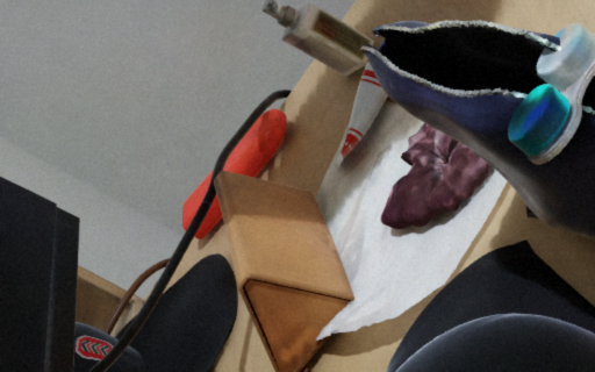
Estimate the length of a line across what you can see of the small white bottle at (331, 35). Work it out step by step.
Actual size ≈ 3.5 cm
Edges: (317, 60), (341, 19)
Size in pixels = √((341 - 317)² + (60 - 19)²) = 48 px
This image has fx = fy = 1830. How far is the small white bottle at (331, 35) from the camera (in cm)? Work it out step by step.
Depth = focal length × actual size / size in pixels = 1830 × 3.5 / 48 = 133.4 cm
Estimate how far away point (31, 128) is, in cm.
219.4
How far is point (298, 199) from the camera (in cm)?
120.0
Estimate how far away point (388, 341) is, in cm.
101.9
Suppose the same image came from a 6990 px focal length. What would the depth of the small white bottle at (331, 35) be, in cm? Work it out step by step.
Depth = focal length × actual size / size in pixels = 6990 × 3.5 / 48 = 509.7 cm
